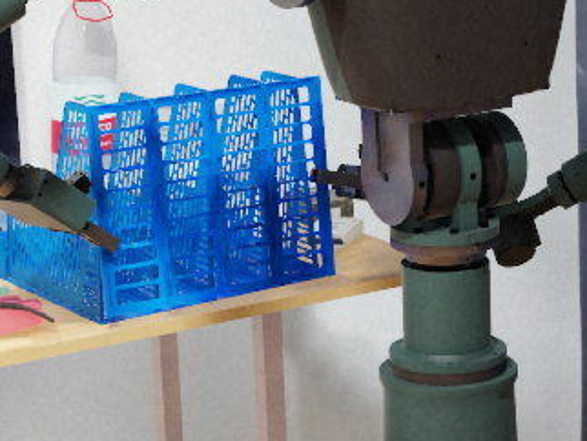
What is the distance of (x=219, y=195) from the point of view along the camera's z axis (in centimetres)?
268.5

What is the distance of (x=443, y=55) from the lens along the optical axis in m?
2.342

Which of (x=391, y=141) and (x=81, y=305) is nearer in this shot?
(x=391, y=141)

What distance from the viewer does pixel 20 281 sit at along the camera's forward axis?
284.1 centimetres

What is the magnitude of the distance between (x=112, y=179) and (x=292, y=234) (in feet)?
0.841

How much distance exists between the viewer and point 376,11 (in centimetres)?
230.7

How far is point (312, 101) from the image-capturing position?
275.8 centimetres

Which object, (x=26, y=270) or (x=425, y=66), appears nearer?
(x=425, y=66)

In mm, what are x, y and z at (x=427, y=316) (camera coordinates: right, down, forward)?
(150, 107, 2469)

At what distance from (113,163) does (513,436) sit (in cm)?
61.8

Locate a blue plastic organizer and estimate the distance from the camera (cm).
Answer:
(327,270), 279.1 cm

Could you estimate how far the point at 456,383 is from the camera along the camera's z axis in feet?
8.083

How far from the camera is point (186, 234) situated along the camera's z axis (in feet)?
9.112

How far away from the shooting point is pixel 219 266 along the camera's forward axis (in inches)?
106.19

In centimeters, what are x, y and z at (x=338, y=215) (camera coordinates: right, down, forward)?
(6.2, -0.6, 307.1)

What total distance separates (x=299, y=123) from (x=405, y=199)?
1.223 feet

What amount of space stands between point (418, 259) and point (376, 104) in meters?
0.204

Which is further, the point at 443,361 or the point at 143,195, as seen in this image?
the point at 143,195
